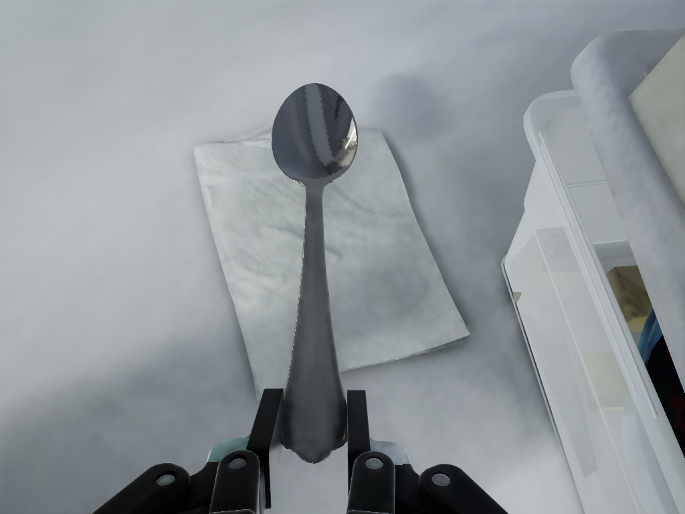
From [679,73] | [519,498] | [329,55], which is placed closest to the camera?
[679,73]

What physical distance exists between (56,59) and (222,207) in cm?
20.5

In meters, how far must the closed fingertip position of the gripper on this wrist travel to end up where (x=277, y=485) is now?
0.084

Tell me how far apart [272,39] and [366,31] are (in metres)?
0.079

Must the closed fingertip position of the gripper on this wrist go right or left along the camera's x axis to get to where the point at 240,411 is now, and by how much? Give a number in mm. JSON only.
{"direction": "left", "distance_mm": 45}

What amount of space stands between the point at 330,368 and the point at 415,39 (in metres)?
0.314

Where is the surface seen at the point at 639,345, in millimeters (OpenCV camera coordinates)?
(118, 35, 189)

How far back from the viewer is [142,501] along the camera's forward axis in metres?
0.121

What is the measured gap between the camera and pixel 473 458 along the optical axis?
0.248 metres

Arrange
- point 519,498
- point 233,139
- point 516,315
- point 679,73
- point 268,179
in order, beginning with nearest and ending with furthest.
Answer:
point 679,73, point 519,498, point 516,315, point 268,179, point 233,139

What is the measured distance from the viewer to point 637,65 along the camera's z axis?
20.1 centimetres

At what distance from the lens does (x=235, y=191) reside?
31.3 centimetres

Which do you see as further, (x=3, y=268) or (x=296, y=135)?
(x=3, y=268)

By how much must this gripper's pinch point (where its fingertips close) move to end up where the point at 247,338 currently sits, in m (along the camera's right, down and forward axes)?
(-0.043, -0.013, 0.089)

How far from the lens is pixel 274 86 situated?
369 millimetres

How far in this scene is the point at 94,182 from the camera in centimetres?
32.4

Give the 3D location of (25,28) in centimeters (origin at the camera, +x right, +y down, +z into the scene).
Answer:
(-26.2, -18.9, 39.3)

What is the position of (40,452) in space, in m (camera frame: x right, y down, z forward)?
(-0.156, 0.101, 0.246)

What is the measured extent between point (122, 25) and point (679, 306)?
1.422ft

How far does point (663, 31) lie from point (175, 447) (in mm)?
304

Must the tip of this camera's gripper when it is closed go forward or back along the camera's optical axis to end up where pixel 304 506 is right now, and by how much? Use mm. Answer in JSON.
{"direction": "forward", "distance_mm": 55}

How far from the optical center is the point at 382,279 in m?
0.292

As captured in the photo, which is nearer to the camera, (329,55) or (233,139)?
(233,139)

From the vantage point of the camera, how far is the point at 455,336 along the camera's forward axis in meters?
0.265

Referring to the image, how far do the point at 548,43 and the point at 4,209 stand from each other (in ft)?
1.408

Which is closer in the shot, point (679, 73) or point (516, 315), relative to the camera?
point (679, 73)

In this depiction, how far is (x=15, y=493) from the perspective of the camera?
23.7 cm
